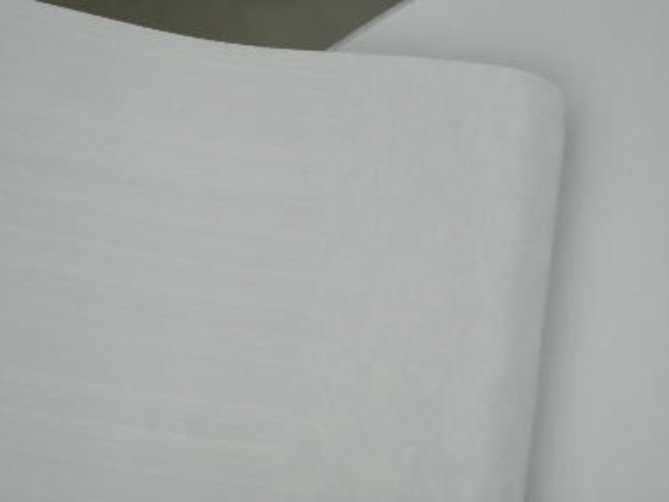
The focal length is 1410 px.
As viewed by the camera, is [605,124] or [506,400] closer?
[506,400]

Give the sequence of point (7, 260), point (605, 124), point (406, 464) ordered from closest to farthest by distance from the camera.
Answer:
point (406, 464)
point (7, 260)
point (605, 124)

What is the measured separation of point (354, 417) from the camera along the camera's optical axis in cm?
34.5

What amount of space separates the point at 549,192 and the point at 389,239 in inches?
1.76

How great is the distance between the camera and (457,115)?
0.364 m

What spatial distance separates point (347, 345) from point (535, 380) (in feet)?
0.159

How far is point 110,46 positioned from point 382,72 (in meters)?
0.074

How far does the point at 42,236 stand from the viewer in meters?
0.361

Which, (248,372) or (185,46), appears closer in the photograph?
(248,372)

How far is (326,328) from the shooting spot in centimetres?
35.4

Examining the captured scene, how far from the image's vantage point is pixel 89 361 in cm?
35.4

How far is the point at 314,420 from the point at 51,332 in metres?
0.070

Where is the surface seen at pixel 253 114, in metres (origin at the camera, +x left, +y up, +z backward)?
(0.022, 0.036, -0.373)

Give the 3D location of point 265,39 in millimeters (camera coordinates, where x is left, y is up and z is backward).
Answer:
(58, 178, -1184)

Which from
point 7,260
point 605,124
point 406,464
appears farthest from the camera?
point 605,124

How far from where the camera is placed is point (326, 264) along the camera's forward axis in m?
0.359

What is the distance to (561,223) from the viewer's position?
384 millimetres

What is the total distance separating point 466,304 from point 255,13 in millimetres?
874

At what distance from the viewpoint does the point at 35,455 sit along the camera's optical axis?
345mm

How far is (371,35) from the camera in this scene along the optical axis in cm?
39.8

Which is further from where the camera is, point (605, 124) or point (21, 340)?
point (605, 124)

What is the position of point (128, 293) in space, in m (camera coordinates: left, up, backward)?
(0.053, -0.011, -0.360)

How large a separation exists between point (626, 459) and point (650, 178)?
0.077m
